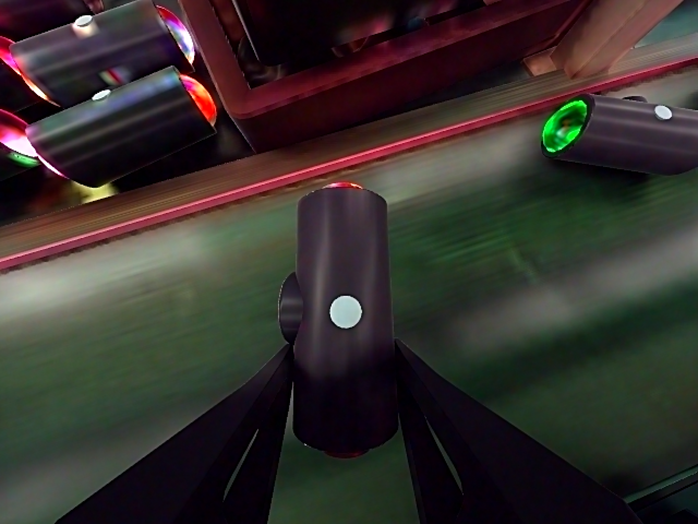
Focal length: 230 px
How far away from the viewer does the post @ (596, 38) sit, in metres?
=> 0.182 metres
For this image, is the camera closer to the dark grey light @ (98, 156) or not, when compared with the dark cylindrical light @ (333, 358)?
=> no
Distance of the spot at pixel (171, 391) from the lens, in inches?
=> 6.2 inches
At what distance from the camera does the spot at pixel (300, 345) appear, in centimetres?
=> 9.1 centimetres
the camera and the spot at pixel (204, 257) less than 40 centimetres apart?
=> yes
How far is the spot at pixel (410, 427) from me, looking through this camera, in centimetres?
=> 8.5 centimetres
